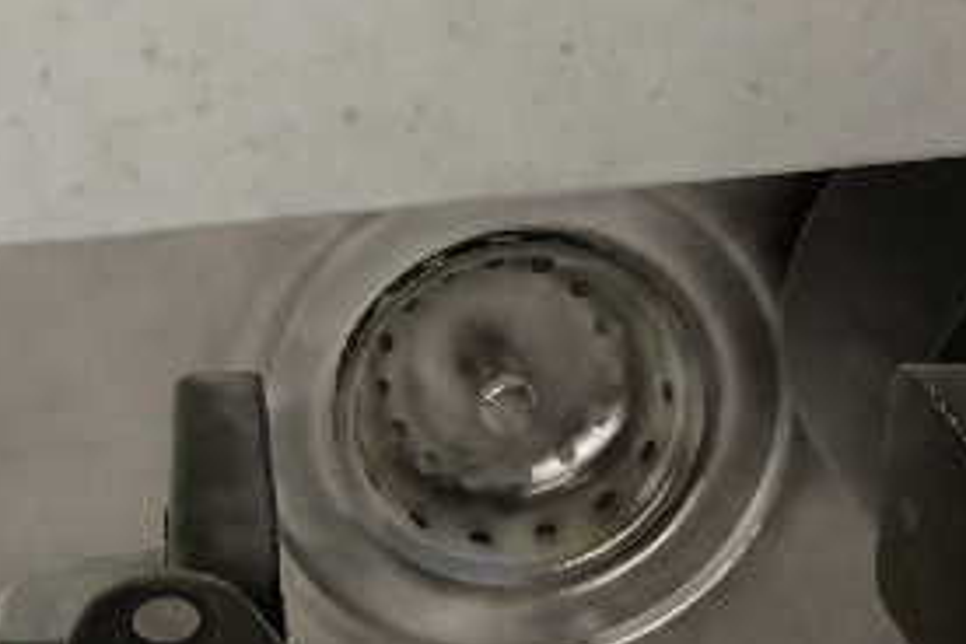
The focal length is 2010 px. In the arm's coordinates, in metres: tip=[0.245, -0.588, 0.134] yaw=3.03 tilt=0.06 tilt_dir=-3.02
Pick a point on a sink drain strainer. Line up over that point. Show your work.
Sink drain strainer: at (519, 344)
Going straight down, the gripper lands at: (401, 144)
Error right in the image: about 0.059 m
Error up in the image: about -0.106 m
Image right, in the arm's axes = (cos(yaw), sin(yaw)) = (cos(3.03), sin(3.03)) = (-0.994, 0.111)
Image up, in the arm's axes = (-sin(yaw), cos(yaw)) = (-0.111, -0.994)
Move = error right * image right + error up * image up = 0.059 * (-0.994, 0.111) + (-0.106) * (-0.111, -0.994) = (-0.047, 0.112) m
New position = tip + move = (0.245, -0.588) + (-0.047, 0.112) = (0.198, -0.476) m
Length of the move = sqrt((-0.047)^2 + 0.112^2) = 0.121 m
Lined up to begin with (within 0.02 m)? 0.121 >= 0.02, so no
